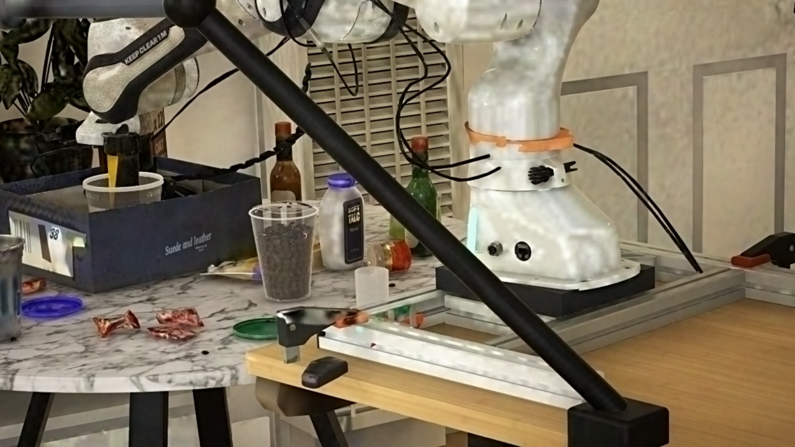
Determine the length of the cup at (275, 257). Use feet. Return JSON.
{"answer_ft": 0.5}
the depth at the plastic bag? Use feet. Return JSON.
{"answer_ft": 9.7}
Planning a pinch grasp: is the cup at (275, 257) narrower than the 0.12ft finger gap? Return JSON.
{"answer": false}
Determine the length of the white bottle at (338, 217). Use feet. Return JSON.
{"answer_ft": 0.4}
